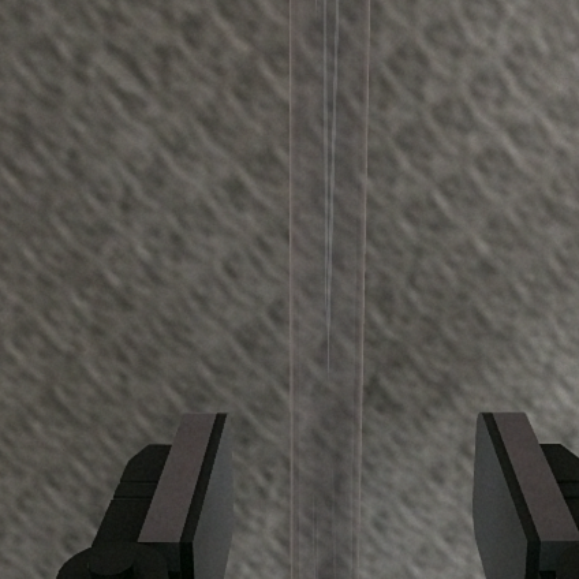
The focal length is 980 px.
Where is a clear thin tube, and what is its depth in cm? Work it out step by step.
Pixel: (316, 501)
Endpoints: (289, 251), (364, 251)
Apparent size = 364 - 289 = 75 px
True size ~ 1.3 cm
Depth = focal length * true size / apparent size = 980 * 1.3 / 75 = 17.0 cm
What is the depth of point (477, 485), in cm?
15.3
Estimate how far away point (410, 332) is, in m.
0.18
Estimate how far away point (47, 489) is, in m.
0.19
